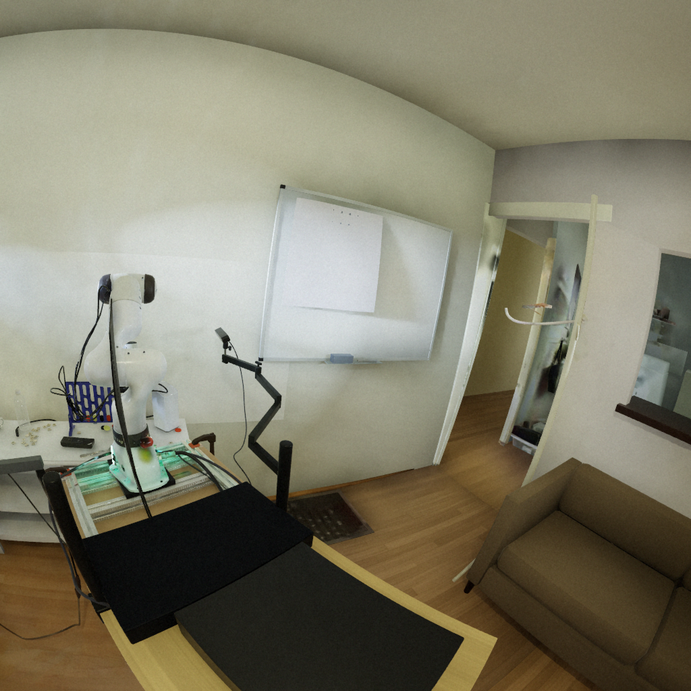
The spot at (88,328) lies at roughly 126 centimeters from the camera.
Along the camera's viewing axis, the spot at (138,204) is 123 centimeters out.
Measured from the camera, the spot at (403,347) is 215 centimeters away.
